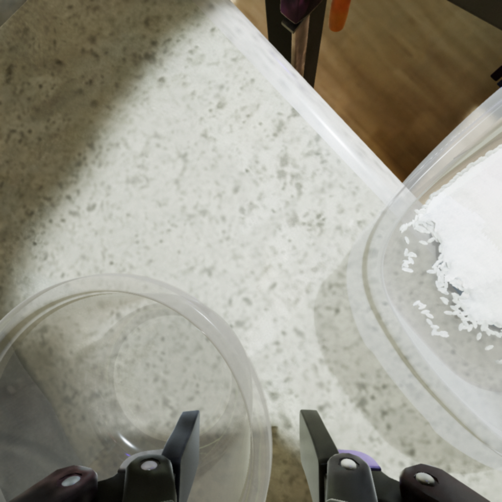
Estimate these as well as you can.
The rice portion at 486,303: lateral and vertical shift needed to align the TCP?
5.3 inches right / 2.0 inches up
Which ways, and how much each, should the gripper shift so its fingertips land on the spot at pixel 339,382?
2.2 inches right / 0.1 inches up / 2.2 inches forward
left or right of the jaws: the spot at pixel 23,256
Left
